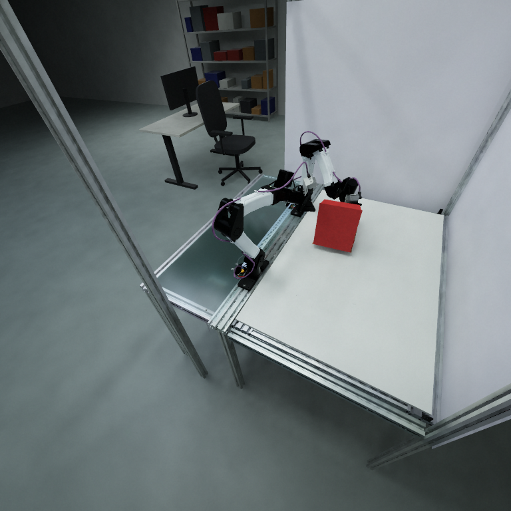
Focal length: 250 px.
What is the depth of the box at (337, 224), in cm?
110.1
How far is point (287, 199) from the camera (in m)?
1.06
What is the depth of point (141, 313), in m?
2.00
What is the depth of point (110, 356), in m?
1.75
